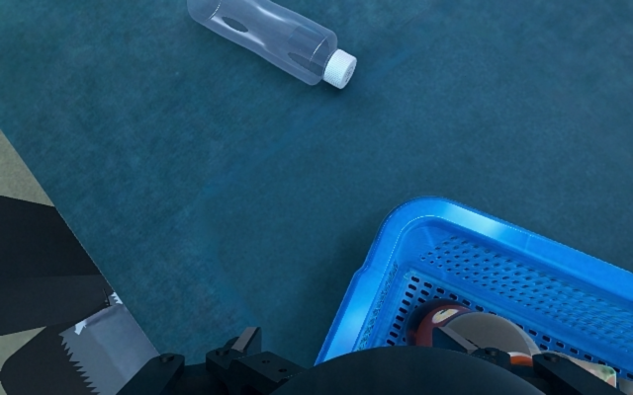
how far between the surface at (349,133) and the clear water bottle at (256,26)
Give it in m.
0.13 meters or so.

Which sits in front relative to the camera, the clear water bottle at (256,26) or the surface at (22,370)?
That would be the clear water bottle at (256,26).

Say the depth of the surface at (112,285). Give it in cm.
The depth is 33 centimeters.

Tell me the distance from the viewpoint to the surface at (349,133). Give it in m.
0.35 meters, roughly.

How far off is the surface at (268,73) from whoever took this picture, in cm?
The surface at (268,73) sits about 37 centimeters away.

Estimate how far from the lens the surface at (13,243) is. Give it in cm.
44 centimeters.

